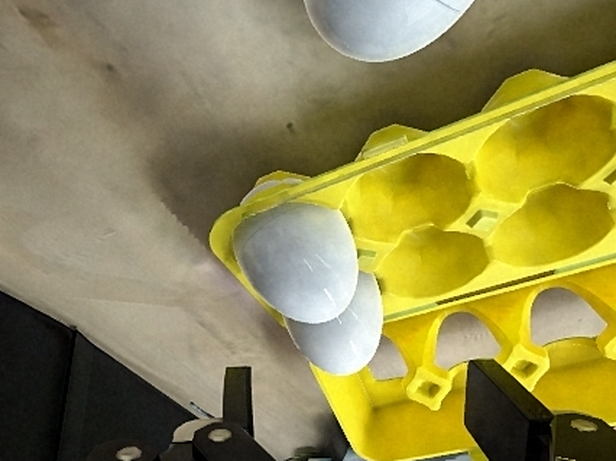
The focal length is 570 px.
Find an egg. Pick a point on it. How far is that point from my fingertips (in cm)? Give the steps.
Where the fingertips would meet: pixel (356, 387), depth ≈ 17.0 cm
Egg: pixel (268, 243), depth ≈ 20.7 cm
Ahead = object depth - fingertip depth = 20.7 - 17.0 = 3.7 cm
Right of the fingertips ≈ -2.4 cm
Down from the fingertips ≈ -4.7 cm
Total distance = √(ahead² + right² + down²) = √(3.7² + (-2.4)² + (-4.7)²) = 6.4 cm
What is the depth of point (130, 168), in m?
0.24
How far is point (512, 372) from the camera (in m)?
0.29
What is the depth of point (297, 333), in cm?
25.0
